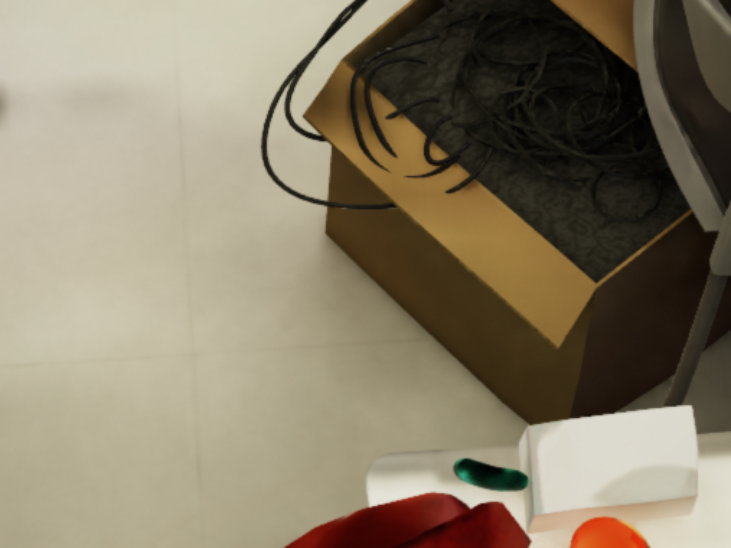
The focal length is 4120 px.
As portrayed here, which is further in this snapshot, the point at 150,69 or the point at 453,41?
the point at 150,69

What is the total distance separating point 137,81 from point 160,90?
1.20 inches

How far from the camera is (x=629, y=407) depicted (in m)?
4.68

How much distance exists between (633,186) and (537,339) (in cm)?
20.7

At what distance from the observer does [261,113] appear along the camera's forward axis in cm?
490.0

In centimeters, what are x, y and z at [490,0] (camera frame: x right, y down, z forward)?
(14.0, -30.5, 460.5)

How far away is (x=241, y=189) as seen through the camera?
4.84m

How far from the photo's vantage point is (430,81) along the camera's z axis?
4536 millimetres

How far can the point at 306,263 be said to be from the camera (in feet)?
15.71

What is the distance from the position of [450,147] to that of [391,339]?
1.081 feet

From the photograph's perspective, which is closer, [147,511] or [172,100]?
[147,511]

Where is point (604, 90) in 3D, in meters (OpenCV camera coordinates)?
(0.260, -0.199, 4.476)

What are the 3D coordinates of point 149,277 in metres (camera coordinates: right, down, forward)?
(-0.250, 0.004, 4.777)

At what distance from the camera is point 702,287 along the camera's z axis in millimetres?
4586

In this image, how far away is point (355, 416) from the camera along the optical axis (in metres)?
4.68

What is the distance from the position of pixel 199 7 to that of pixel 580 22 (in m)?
0.69

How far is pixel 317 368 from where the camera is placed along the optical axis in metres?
4.71

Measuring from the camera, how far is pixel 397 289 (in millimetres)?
4735

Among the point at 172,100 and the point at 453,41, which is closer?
the point at 453,41

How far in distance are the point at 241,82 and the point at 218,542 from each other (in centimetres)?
62.4

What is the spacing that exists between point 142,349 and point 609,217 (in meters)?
0.61
